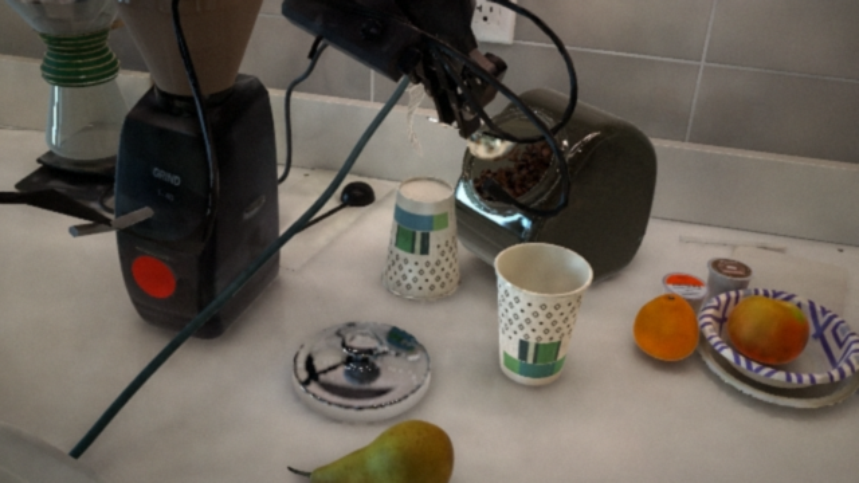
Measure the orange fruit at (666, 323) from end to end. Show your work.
Real size ≈ 6.5 cm
Opposite edges: (666, 294), (666, 360)
Apparent size = 360 − 294 = 66 px
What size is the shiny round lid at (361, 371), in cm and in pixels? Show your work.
Real size ≈ 12.6 cm
Opposite edges: (292, 371), (429, 371)
Apparent size = 429 − 292 = 137 px
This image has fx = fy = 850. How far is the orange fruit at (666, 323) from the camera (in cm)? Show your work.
Depth = focal length × real size ÷ apparent size = 850 × 6.5 ÷ 66 = 83.7 cm
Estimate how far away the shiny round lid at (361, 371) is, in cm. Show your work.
Depth = focal length × real size ÷ apparent size = 850 × 12.6 ÷ 137 = 78.2 cm
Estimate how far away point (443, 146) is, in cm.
111.3
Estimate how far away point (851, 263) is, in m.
1.02
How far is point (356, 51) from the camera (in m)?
0.62
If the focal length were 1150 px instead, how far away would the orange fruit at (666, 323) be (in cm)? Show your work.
Depth = focal length × real size ÷ apparent size = 1150 × 6.5 ÷ 66 = 113.3 cm
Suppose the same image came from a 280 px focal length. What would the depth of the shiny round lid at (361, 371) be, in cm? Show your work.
Depth = focal length × real size ÷ apparent size = 280 × 12.6 ÷ 137 = 25.8 cm
